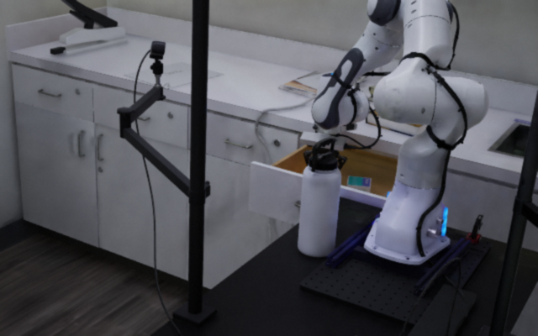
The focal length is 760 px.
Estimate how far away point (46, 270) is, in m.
3.211
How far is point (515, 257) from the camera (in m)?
1.427
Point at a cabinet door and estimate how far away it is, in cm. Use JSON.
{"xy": [72, 162], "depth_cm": 310.9}
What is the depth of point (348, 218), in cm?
200.3
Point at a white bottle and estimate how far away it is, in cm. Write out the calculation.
Location: (324, 239)
Edge pixels: (300, 210), (337, 213)
Span in the image = sqrt((337 - 300)^2 + (213 - 210)^2) = 37 px
Actual span: about 8.7 cm
Distance from the camera = focal length * actual span / span in the image = 760 * 8.7 / 37 = 178.7 cm
